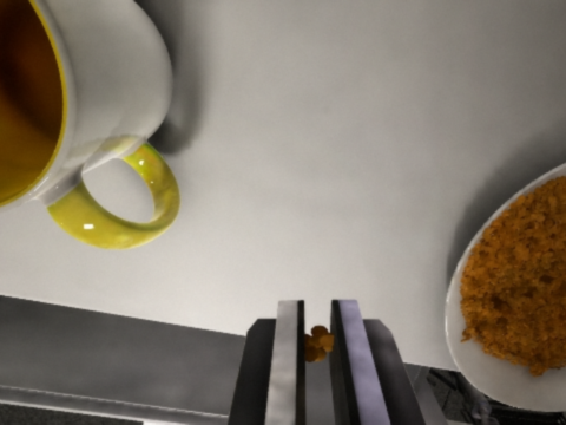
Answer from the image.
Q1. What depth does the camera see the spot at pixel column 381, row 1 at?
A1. The estimated depth of the spot at pixel column 381, row 1 from the camera is 17.4 cm.

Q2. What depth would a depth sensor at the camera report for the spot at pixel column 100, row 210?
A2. The spot at pixel column 100, row 210 appears at a camera distance of 12.2 cm.

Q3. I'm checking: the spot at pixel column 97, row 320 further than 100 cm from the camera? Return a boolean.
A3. False

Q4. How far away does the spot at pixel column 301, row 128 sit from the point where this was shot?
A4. As far as I can tell, the spot at pixel column 301, row 128 is 19.5 cm from the camera.

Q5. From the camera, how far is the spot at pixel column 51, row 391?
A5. The depth of the spot at pixel column 51, row 391 is 35.9 cm.

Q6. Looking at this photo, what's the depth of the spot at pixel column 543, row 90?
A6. The depth of the spot at pixel column 543, row 90 is 18.8 cm.

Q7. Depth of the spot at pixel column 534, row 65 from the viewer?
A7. The spot at pixel column 534, row 65 is at a depth of 18.4 cm.

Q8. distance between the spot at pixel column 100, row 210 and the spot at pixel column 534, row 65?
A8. The Euclidean distance from the spot at pixel column 100, row 210 to the spot at pixel column 534, row 65 measures 21.5 cm.

